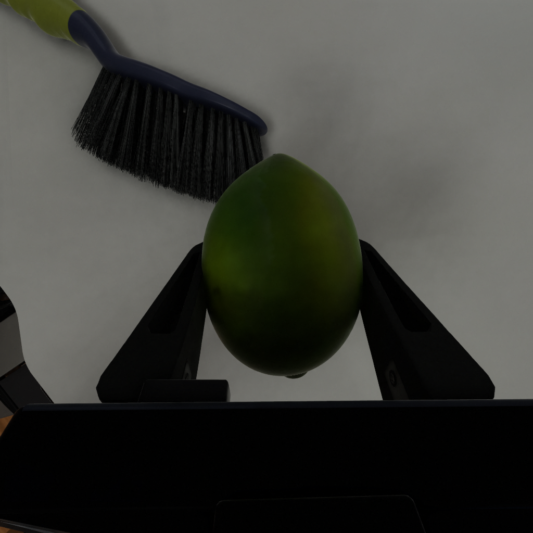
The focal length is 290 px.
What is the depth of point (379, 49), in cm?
22.7
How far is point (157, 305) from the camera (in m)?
0.09
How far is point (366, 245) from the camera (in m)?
0.12
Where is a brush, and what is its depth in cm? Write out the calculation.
Location: (216, 154)
Edge pixels: (87, 150), (142, 62)
Span in pixels = √((142 − 87)² + (150 − 62)²) = 104 px
True span ≈ 7.0 cm
Depth = focal length × true span ÷ span in pixels = 290 × 7.0 ÷ 104 = 19.5 cm
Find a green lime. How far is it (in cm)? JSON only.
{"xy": [295, 293], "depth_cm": 8.6}
